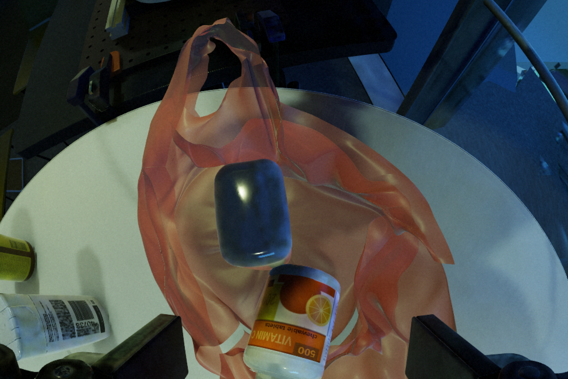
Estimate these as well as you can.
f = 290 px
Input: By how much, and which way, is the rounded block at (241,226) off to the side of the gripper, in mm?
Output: 30 mm left.
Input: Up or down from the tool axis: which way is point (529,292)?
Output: Down.
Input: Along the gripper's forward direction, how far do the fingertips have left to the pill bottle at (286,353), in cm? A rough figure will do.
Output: 7 cm.
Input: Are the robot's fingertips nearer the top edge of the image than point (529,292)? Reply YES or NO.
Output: NO.
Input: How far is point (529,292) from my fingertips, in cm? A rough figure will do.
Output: 31 cm.
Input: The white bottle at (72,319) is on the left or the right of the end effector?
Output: Left.
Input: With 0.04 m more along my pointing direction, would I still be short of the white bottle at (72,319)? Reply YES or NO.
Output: YES.
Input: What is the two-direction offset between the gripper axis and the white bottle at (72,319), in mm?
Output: 181 mm left / 50 mm down.
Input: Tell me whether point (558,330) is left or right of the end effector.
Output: Right.
